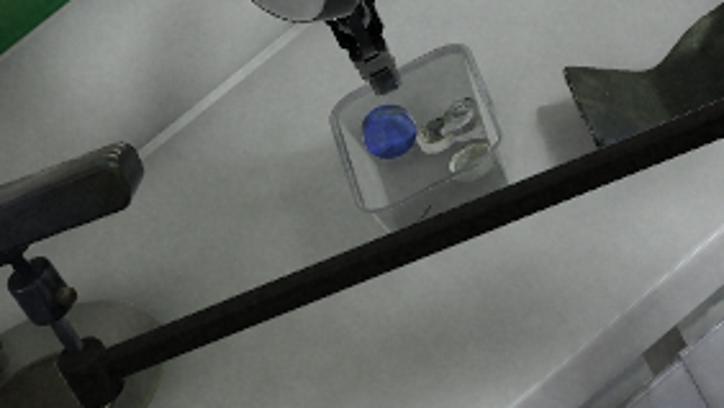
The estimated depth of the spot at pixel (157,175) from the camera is three hundred ninety-four centimetres.
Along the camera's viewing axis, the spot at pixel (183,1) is three hundred ninety-five centimetres out.
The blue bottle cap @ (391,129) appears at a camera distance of three hundred seventy-eight centimetres.
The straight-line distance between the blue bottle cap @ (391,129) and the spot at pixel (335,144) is eight centimetres.
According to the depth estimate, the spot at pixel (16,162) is three hundred ninety-two centimetres from the camera.
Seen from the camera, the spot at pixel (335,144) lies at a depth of three hundred eighty-six centimetres.
